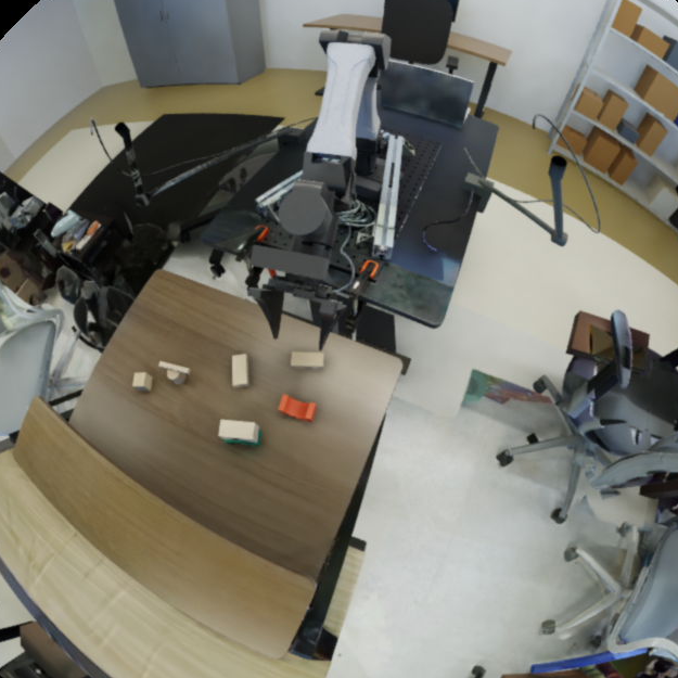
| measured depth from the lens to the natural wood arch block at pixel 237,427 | 20.0 inches. |
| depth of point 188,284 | 27.6 inches. |
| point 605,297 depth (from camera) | 59.7 inches. |
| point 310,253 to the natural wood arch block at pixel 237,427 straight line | 11.7 inches. |
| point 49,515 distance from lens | 13.8 inches. |
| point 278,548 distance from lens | 18.7 inches. |
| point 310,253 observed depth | 17.1 inches. |
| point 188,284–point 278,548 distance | 22.9 inches. |
